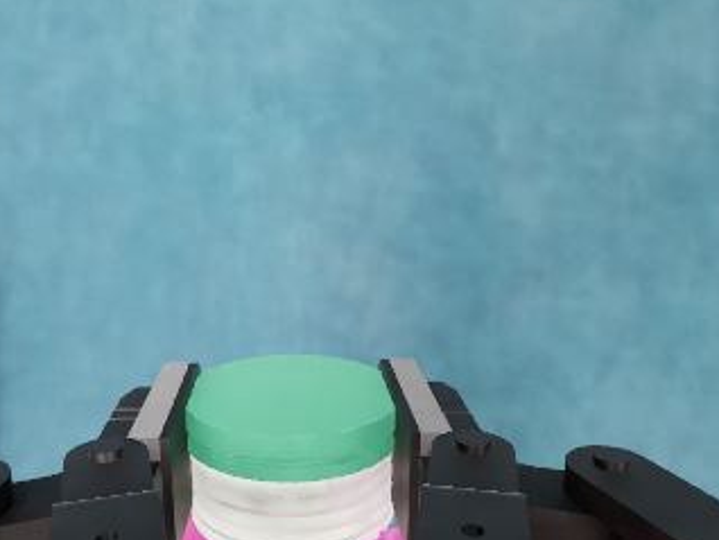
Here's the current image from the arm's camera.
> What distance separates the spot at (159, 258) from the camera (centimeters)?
27.1 cm.
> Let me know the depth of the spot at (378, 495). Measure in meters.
0.135 m.
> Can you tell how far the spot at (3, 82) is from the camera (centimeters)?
26.6 cm.
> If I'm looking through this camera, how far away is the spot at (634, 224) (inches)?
11.0 in.
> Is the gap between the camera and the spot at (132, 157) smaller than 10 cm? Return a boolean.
False
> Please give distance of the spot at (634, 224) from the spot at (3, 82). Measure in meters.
0.230 m.
